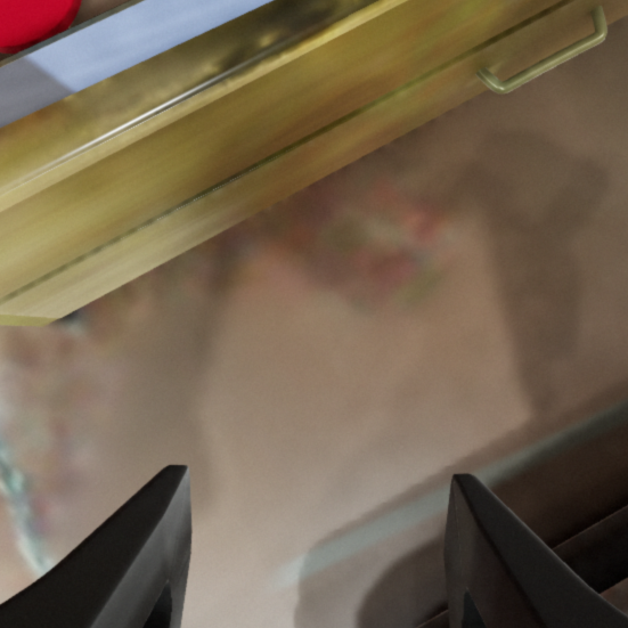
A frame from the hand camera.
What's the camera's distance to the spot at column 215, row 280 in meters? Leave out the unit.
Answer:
0.636
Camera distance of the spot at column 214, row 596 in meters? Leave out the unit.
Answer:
0.635
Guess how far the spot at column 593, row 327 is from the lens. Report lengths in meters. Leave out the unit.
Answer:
0.634
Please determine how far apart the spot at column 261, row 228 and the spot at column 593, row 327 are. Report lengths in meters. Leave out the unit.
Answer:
0.271
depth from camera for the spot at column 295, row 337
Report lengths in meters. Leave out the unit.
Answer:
0.635
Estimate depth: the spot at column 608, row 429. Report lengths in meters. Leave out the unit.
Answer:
0.634
